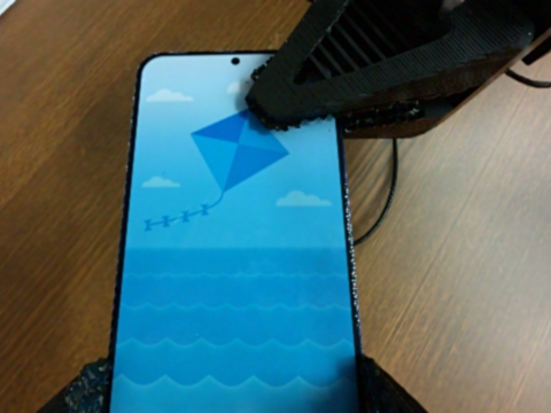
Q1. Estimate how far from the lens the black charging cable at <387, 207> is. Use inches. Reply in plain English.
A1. From the lens, the black charging cable at <387, 207> is about 10.6in away.

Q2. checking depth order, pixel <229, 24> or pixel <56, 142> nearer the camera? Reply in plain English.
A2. Looking at pixel <229, 24> and pixel <56, 142>, the camera sits closer to pixel <56, 142>.

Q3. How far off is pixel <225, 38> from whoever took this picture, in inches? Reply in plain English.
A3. The picture puts pixel <225, 38> at a depth of 11.9in.

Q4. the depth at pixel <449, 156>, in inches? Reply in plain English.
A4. Along the camera's viewing axis, pixel <449, 156> is 11.9in out.

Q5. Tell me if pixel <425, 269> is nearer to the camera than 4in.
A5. No

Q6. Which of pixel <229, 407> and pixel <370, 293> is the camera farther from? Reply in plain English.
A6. Of pixel <229, 407> and pixel <370, 293>, the one farther from the camera is pixel <370, 293>.

